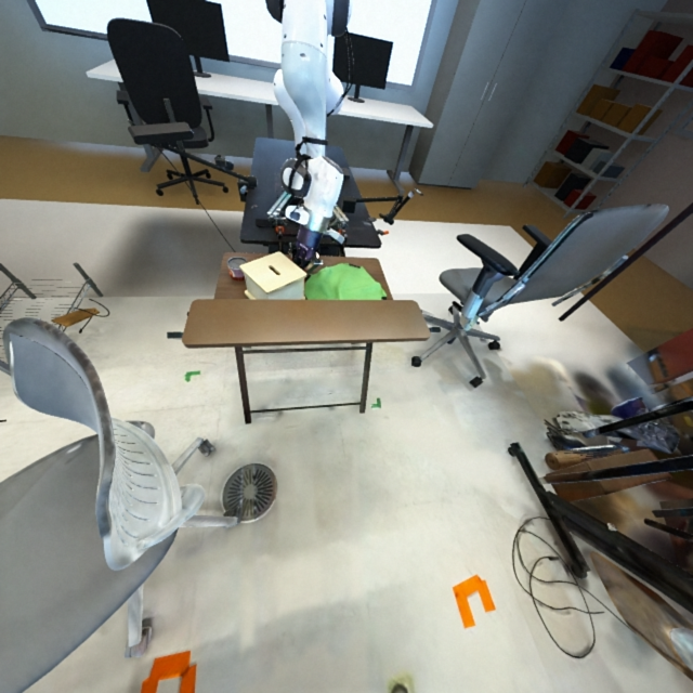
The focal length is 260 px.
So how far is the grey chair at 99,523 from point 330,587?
3.1 ft
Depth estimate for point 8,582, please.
1.9 ft
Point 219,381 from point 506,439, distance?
5.4 ft
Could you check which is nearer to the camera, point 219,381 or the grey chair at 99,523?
the grey chair at 99,523
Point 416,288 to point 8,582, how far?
7.7 ft
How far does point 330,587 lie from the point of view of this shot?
3.2 ft
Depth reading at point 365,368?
4.3 ft
